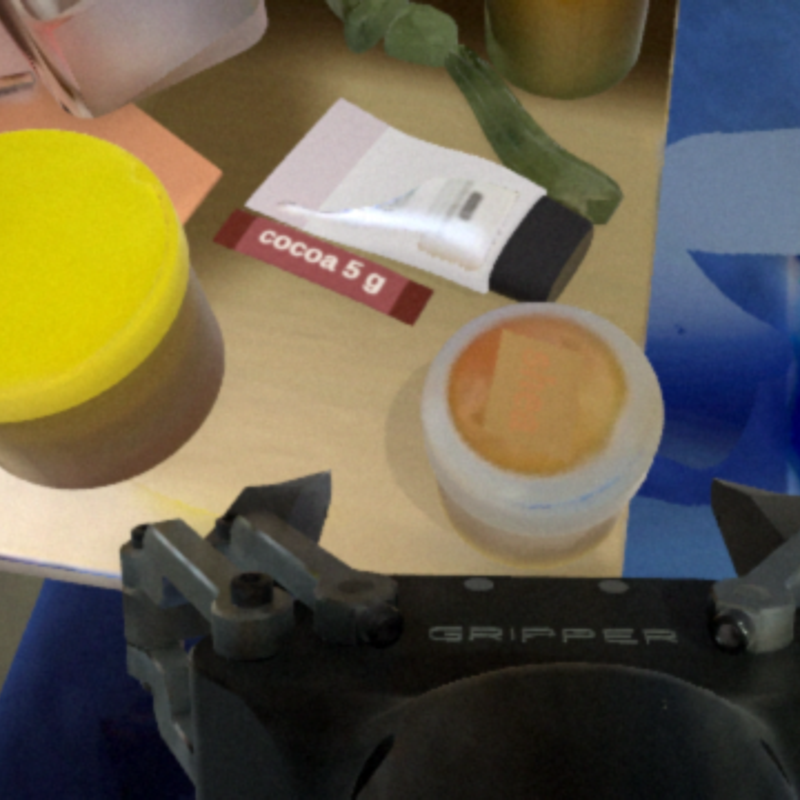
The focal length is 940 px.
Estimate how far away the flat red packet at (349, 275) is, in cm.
37.3
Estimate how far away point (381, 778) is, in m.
0.089
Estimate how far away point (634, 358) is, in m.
0.273
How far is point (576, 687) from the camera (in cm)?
8.8
